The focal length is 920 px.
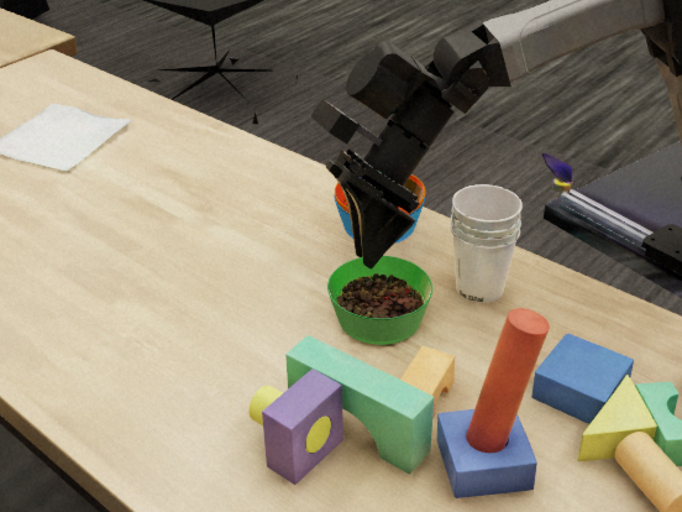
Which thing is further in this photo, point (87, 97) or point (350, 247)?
point (87, 97)

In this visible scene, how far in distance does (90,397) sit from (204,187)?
0.44m

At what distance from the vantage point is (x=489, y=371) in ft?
2.77

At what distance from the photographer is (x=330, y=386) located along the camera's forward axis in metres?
0.89

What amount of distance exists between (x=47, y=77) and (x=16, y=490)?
1.03 meters

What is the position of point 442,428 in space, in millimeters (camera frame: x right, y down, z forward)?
(97, 165, 895)

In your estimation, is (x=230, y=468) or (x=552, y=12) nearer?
(x=230, y=468)

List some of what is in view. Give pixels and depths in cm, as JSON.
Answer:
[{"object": "green bowl", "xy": [340, 277], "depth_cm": 109.2}, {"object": "purple block", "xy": [281, 450], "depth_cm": 87.3}, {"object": "green arch block", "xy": [669, 428], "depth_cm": 89.3}, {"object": "yellow triangle block", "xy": [625, 422], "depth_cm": 90.0}, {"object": "red cylinder block", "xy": [513, 353], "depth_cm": 81.6}, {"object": "long green block", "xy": [370, 395], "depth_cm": 87.8}]

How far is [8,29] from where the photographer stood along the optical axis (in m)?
1.85

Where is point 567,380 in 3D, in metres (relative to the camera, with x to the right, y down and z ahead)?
(0.228, 0.125, 0.948)

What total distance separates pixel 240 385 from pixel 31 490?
1.37m

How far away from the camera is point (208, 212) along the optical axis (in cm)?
128.1

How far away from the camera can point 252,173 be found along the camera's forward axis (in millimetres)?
1364

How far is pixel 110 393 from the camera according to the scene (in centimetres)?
99.0

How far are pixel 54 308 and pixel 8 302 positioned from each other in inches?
2.50

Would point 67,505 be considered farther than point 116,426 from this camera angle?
Yes

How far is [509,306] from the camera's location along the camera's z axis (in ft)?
3.62

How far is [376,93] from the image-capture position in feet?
3.29
